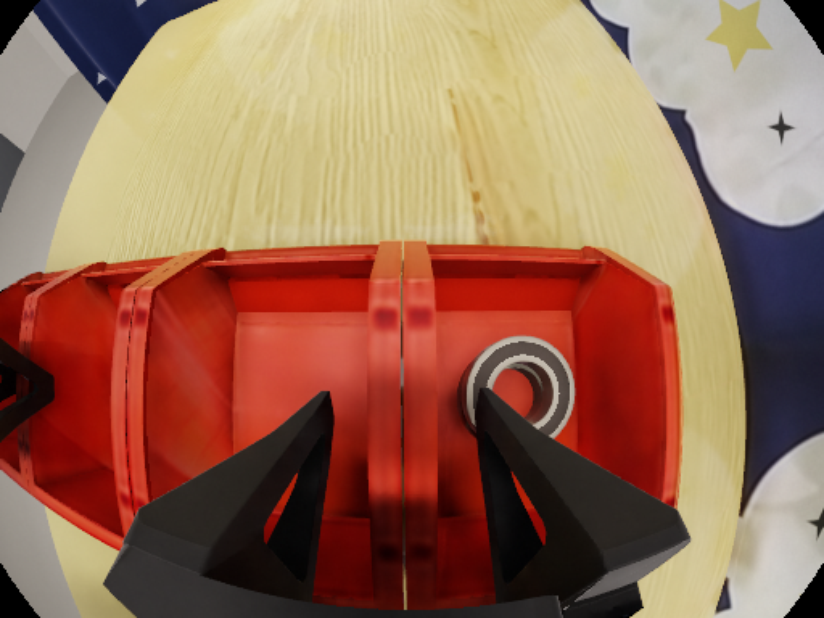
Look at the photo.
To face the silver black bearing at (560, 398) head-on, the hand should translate 7.3 cm to the right and 2.4 cm down.
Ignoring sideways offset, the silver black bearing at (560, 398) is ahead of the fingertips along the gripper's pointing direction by 2.4 cm.
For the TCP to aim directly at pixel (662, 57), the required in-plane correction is 27.6 cm to the right and 22.2 cm up.
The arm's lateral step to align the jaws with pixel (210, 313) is 9.9 cm to the left.
